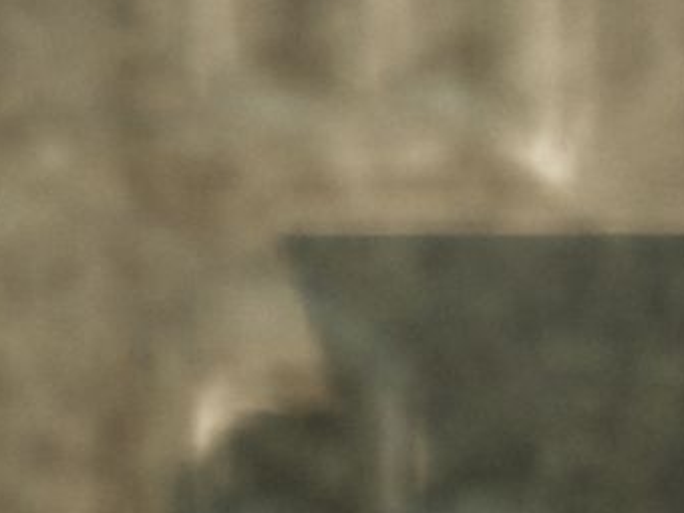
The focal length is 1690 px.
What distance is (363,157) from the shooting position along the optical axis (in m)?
0.09

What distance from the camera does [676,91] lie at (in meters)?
0.09

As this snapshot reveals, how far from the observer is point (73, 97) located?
0.09 metres

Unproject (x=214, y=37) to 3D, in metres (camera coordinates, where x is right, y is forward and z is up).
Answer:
(-0.006, 0.086, 0.011)

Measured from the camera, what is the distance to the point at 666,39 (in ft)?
0.29

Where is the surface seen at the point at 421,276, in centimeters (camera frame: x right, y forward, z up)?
(0.4, 8.8, -0.1)

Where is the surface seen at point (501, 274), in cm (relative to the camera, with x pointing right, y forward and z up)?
(0.8, 8.8, -0.1)

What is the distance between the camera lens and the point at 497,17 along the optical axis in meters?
0.09

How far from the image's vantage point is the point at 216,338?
8.5 centimetres

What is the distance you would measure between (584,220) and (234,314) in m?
0.02

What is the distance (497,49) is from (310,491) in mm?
24

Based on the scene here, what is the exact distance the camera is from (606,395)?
0.09m

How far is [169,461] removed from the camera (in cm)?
8.5

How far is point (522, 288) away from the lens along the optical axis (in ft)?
0.29
